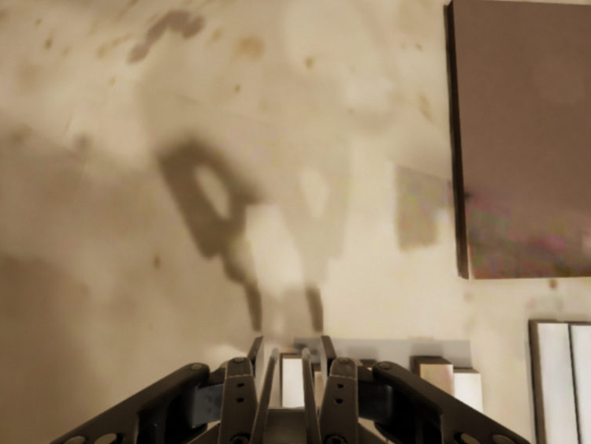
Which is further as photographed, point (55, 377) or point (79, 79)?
point (79, 79)

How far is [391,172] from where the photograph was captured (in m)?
0.187

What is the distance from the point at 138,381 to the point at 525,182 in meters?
0.312

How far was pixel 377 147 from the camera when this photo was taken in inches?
7.42

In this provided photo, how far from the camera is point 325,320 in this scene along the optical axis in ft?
0.581

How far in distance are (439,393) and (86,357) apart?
0.223 meters

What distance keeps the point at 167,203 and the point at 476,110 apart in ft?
0.793

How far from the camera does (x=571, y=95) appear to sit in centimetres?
18.3

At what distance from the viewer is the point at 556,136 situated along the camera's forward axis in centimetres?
18.0

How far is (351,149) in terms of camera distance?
7.42 inches

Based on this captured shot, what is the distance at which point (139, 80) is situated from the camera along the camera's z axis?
0.194 metres

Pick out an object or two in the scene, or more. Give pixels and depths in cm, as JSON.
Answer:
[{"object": "white slat", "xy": [545, 341], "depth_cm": 16.9}]

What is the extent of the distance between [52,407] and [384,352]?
23.8cm

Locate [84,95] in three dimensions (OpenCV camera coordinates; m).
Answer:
(-0.168, -0.100, 0.194)

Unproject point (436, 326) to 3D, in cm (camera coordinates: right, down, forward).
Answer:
(10.1, 7.5, 17.6)

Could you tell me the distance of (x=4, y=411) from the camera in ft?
0.562
